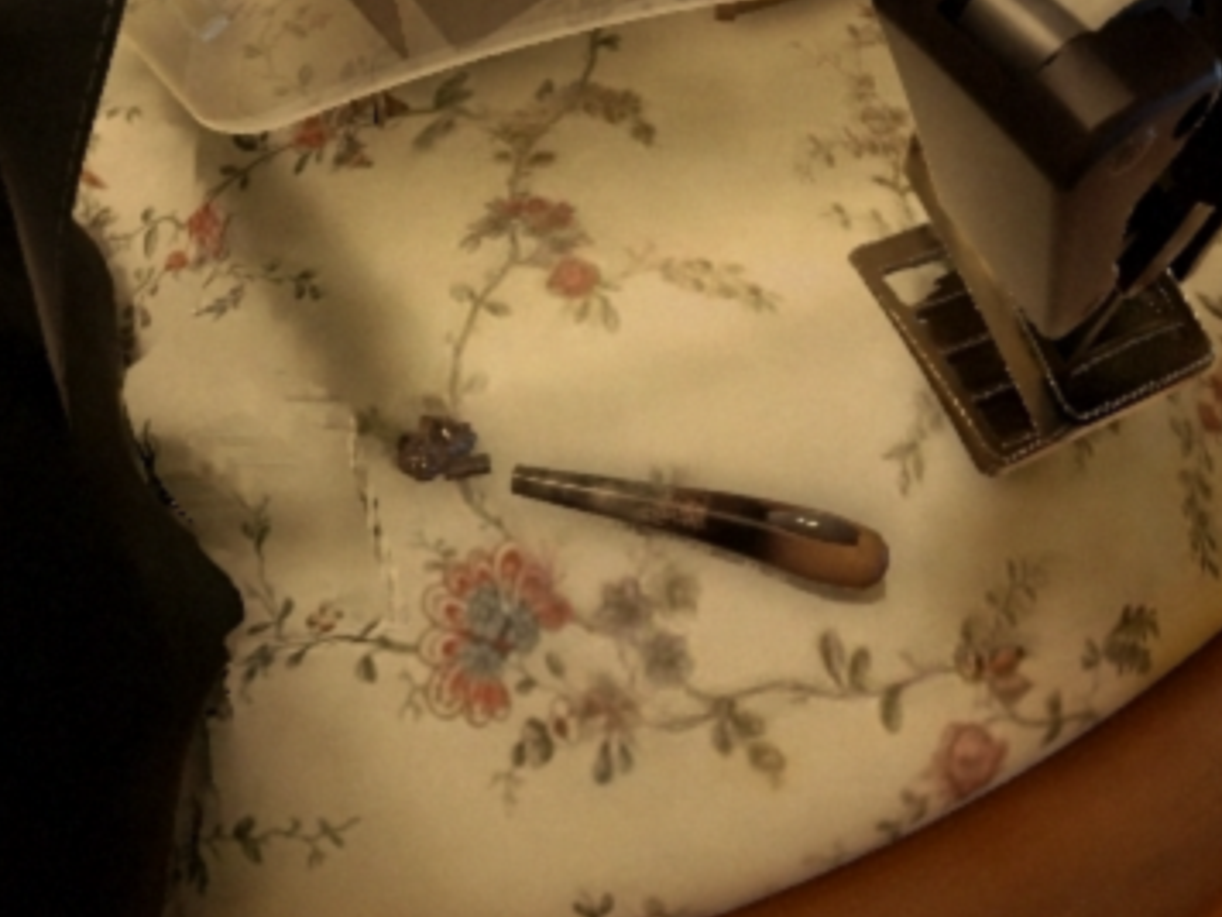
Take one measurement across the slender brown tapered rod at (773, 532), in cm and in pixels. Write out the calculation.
Real size ≈ 7.8 cm
Edges: (563, 470), (888, 567)
Size in the image = sqrt((888 - 563)^2 + (567 - 470)^2) = 339 px
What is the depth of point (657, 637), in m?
0.177
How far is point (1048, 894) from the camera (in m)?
0.090
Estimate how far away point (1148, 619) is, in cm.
16.2
